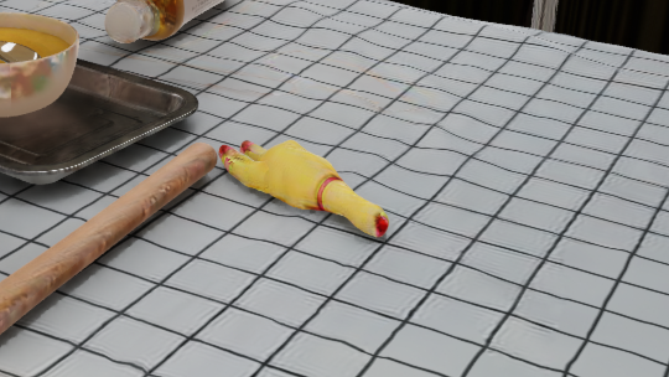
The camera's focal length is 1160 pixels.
<question>the spot at pixel (x=21, y=120) further from lens than the drink bottle at (x=176, y=3)
True or false?</question>
<answer>false</answer>
<question>Q: distance between the drink bottle at (x=176, y=3) and the yellow rubber chicken at (x=290, y=175) in millimetres? Use a full sentence.</question>
<answer>Measured point to point, the drink bottle at (x=176, y=3) and the yellow rubber chicken at (x=290, y=175) are 322 mm apart.</answer>
<question>Give an estimate of the distance between the spot at pixel (x=213, y=251) and the spot at pixel (x=296, y=102). Report lengths in millimetres. Use a full sentence.</question>
<answer>distance from the spot at pixel (x=213, y=251) to the spot at pixel (x=296, y=102) is roughly 251 mm</answer>
